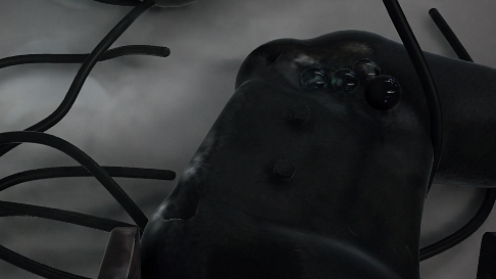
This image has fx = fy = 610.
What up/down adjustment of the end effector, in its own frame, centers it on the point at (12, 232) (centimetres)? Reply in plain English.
In the tool frame, the vertical correction needed to align with the point at (12, 232) is 1.8 cm down.
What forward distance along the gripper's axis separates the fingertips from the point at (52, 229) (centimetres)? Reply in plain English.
The gripper's remaining advance to be level with the point at (52, 229) is 4.6 cm.
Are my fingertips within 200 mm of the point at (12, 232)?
Yes
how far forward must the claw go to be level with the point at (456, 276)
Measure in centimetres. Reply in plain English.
In the gripper's forward direction, the gap from the tips to the point at (456, 276) measures 3.5 cm.
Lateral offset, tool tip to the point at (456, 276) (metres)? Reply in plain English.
To be in line with the point at (456, 276), the fingertips should slide 0.062 m to the right.
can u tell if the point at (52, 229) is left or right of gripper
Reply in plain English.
Relative to the gripper, the point at (52, 229) is on the left.
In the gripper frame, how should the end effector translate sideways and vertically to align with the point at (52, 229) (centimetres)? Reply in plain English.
To line the gripper up with the point at (52, 229) in its own frame, it should move 7.9 cm to the left and 1.7 cm down.
